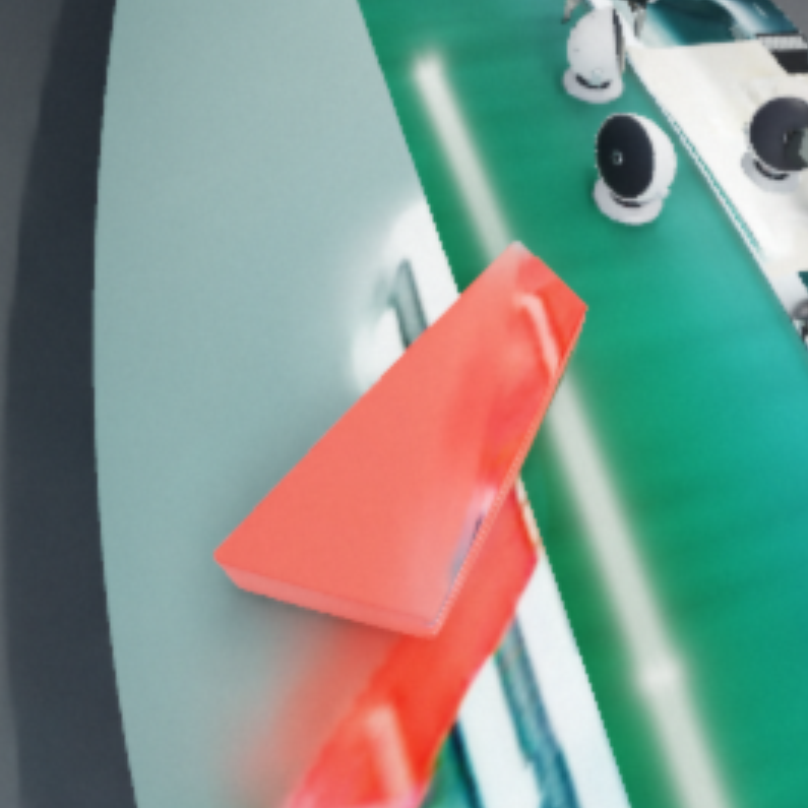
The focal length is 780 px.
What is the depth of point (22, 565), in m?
1.511
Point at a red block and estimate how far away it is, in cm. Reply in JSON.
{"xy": [376, 553], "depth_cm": 68.9}
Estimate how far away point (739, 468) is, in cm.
83.7
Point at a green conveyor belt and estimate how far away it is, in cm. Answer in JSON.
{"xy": [675, 443], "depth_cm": 85.2}
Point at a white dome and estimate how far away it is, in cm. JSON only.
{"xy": [589, 47], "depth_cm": 106.6}
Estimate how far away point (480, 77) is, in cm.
117.9
